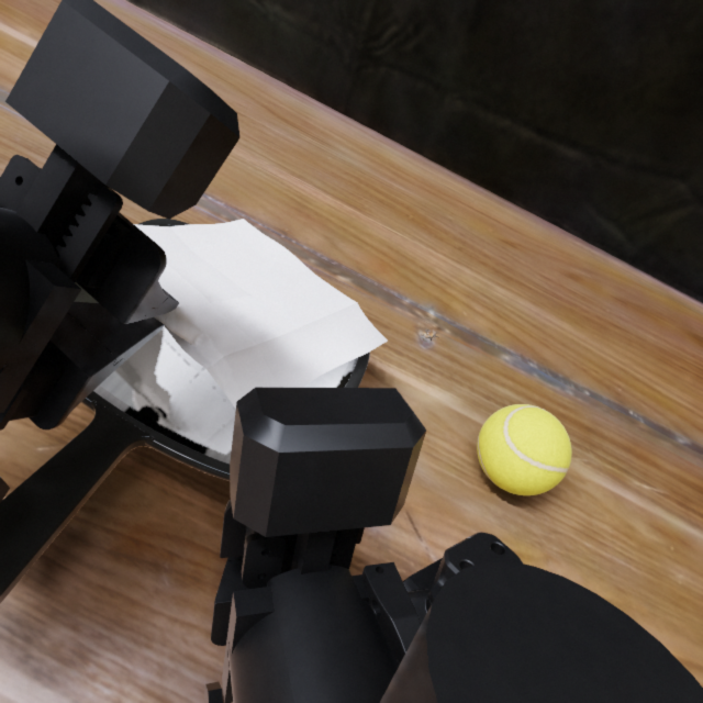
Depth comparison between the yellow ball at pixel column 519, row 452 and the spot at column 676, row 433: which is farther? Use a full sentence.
For the yellow ball at pixel column 519, row 452 versus the spot at column 676, row 433, the deeper object is the spot at column 676, row 433.

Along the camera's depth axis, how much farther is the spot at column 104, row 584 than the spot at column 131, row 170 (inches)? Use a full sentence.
In this image, the spot at column 104, row 584 is behind the spot at column 131, row 170 by roughly 5.0 inches.

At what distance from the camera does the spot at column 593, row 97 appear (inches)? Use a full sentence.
The spot at column 593, row 97 is at a depth of 22.0 inches.

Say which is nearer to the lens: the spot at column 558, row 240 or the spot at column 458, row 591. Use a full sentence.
In the depth comparison of the spot at column 558, row 240 and the spot at column 458, row 591, the closer one is the spot at column 458, row 591.

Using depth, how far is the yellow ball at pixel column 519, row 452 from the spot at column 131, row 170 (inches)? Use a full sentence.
From the yellow ball at pixel column 519, row 452 to the spot at column 131, row 170 it is 11.4 inches.

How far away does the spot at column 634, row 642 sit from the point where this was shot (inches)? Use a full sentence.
In this image, the depth of the spot at column 634, row 642 is roughly 4.0 inches.

